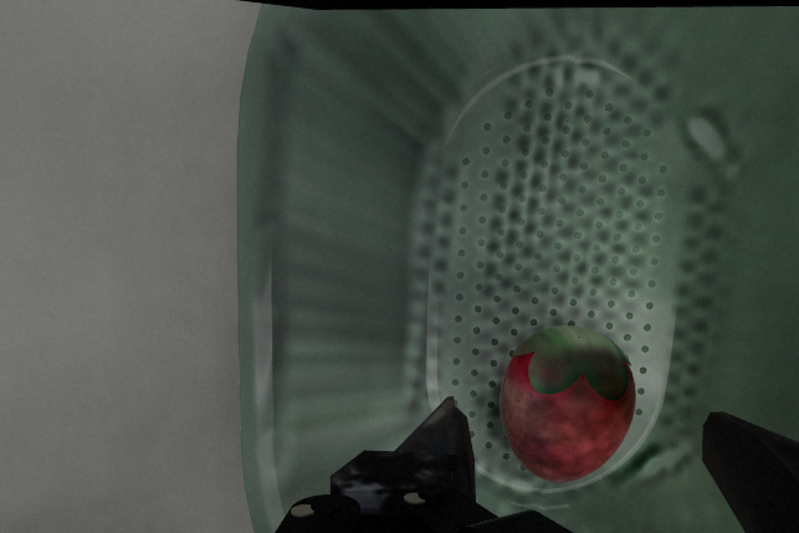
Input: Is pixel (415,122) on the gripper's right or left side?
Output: left
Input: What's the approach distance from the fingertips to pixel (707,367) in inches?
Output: 1.6 inches
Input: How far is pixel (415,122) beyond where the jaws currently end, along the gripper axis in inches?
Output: 1.4 inches
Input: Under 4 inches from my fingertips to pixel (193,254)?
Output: nope
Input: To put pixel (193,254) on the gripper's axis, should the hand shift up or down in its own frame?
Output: up
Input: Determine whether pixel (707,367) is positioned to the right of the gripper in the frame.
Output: yep
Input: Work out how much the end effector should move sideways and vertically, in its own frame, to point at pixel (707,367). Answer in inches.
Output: 2.3 inches right; 0.4 inches up
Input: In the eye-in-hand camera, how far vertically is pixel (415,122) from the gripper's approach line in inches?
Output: 4.0 inches up
